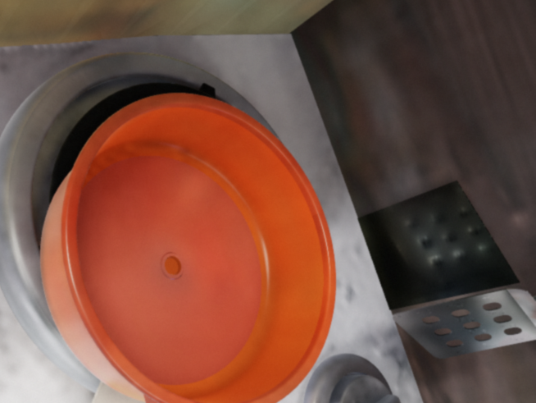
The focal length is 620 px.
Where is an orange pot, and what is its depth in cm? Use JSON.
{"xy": [234, 249], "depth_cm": 20.6}
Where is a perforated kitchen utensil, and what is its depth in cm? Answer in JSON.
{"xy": [419, 329], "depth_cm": 21.3}
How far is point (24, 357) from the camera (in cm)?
19.3
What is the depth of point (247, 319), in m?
0.202
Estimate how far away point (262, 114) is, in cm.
28.0
